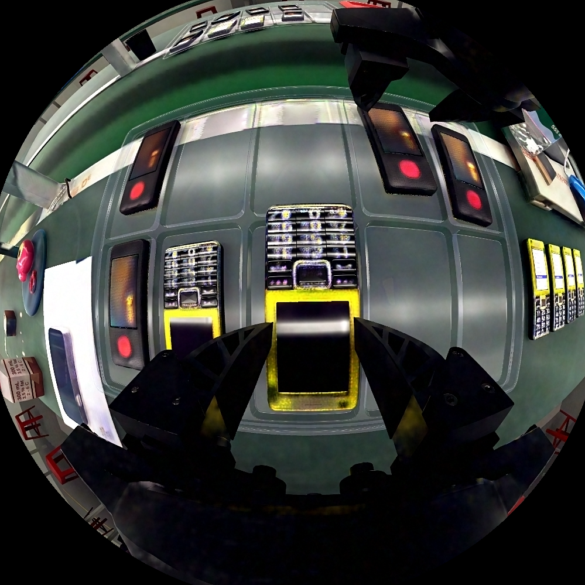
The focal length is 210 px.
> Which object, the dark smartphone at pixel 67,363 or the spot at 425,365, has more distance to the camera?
The dark smartphone at pixel 67,363 lies farther out.
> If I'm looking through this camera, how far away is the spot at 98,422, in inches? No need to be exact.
Its depth is about 7 inches.
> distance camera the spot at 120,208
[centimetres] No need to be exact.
The spot at 120,208 sits about 17 centimetres away.
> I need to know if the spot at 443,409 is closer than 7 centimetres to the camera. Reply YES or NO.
YES
